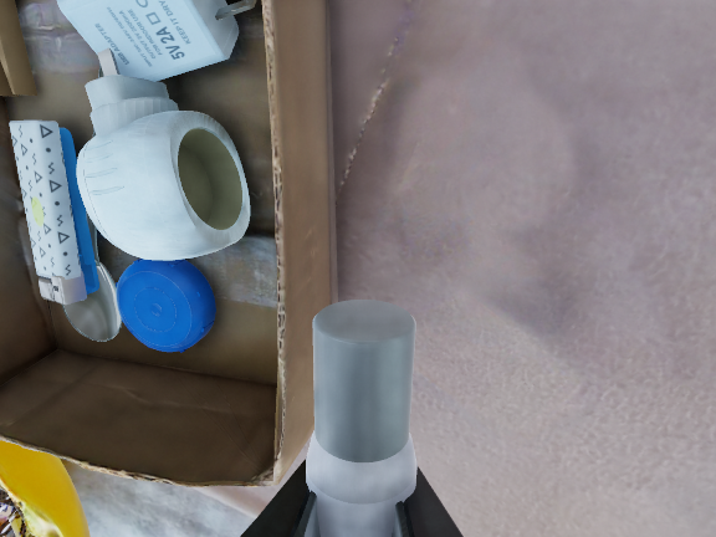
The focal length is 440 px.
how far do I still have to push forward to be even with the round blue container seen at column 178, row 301 ~122 mm
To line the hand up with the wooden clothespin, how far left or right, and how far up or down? left by 159 mm, up by 100 mm
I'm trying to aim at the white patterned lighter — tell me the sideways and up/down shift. left by 139 mm, up by 22 mm
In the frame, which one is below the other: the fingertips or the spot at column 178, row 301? the fingertips
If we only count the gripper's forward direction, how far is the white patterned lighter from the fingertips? ~117 mm
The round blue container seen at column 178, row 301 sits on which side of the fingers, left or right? left
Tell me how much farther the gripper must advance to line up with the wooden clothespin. ~139 mm
